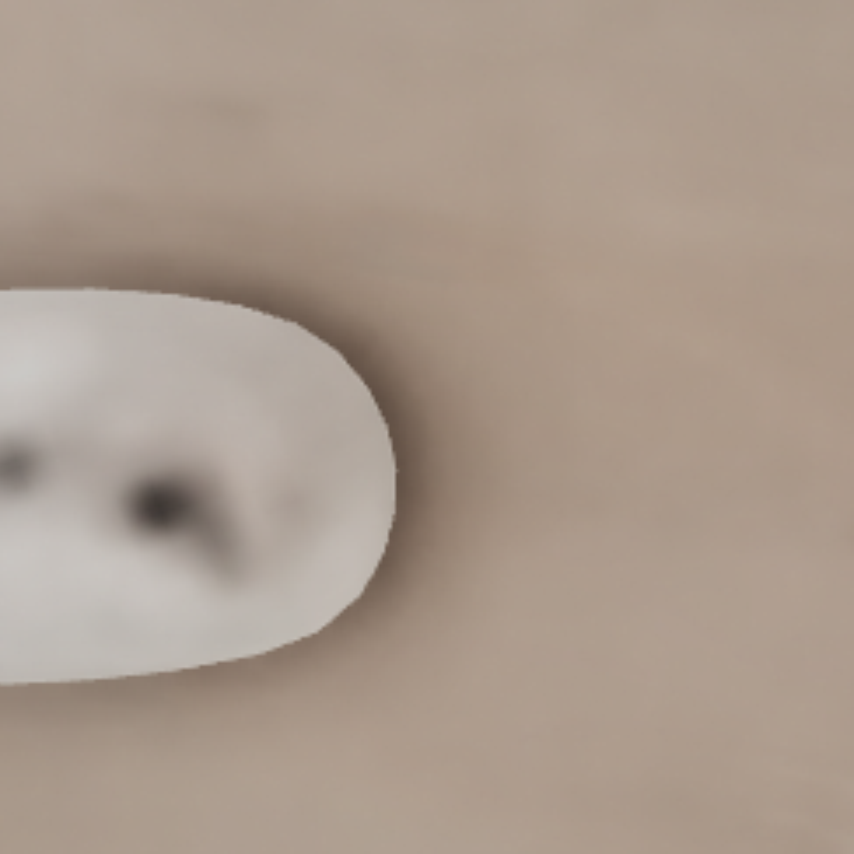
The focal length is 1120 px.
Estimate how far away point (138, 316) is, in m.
0.169
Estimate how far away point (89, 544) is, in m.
0.161
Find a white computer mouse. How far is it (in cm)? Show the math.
Location: (260, 439)
Opposite edges: (22, 291), (22, 682)
Apparent size = 682 − 291 = 391 px
Actual size ≈ 5.9 cm
Distance = focal length × actual size / apparent size = 1120 × 5.9 / 391 = 16.9 cm
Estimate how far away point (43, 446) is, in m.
0.160
